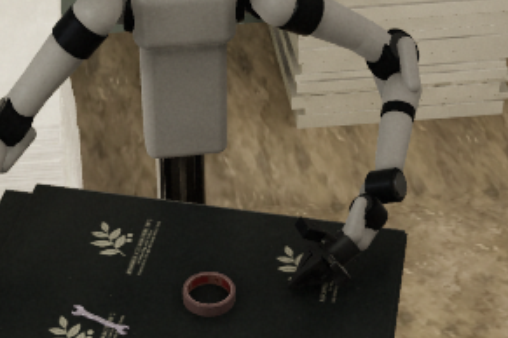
the tape roll - width = 9 cm
